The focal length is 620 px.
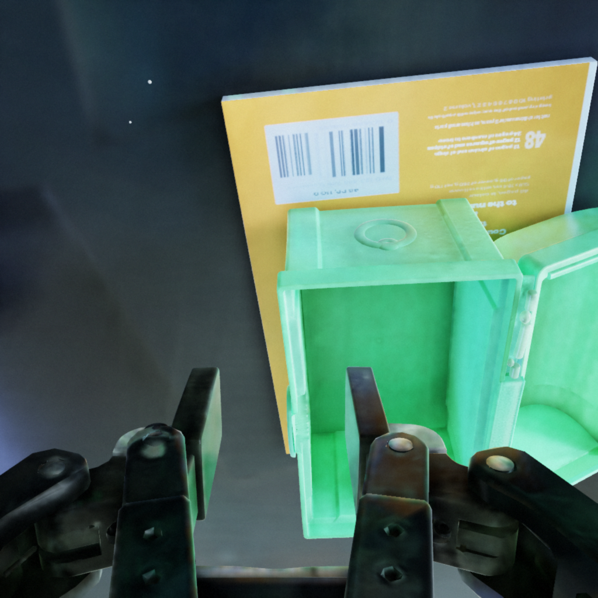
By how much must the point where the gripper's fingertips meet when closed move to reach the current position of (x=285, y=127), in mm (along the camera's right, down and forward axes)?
(0, -90, 57)

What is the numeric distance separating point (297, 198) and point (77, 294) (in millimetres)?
111

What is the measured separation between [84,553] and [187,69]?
0.541 feet

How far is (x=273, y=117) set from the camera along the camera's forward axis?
8.79 inches

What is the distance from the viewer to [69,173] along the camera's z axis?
0.797 feet

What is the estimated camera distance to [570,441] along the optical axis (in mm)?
300

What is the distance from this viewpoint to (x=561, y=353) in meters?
0.289

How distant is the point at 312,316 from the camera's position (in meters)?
0.271

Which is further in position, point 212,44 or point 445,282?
point 445,282

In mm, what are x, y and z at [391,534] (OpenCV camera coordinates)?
(14, 36, 94)

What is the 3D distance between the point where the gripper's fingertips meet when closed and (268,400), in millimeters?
152

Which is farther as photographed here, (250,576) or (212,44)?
(212,44)

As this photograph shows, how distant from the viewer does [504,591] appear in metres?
0.116

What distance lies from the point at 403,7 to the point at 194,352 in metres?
0.176

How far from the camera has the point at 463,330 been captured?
0.831ft

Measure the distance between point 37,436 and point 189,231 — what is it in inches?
6.26

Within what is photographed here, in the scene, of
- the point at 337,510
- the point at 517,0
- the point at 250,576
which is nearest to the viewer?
the point at 250,576

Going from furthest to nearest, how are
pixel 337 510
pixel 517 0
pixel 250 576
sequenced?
pixel 337 510, pixel 517 0, pixel 250 576

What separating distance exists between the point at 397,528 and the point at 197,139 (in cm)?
17.8

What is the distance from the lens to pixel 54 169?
242 mm

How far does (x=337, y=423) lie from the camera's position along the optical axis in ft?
1.021

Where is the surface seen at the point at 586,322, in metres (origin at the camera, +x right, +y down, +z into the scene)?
(0.128, 0.011, 0.275)

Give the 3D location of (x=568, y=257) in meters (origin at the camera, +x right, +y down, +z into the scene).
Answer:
(0.085, -0.013, 0.196)

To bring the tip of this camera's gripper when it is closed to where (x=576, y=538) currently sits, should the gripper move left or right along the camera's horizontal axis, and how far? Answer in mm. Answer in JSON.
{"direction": "right", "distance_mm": 48}

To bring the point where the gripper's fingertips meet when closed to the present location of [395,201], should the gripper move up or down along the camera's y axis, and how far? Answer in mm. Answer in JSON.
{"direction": "up", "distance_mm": 66}

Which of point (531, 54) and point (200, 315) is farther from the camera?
point (200, 315)

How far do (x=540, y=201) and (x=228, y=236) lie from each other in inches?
5.00
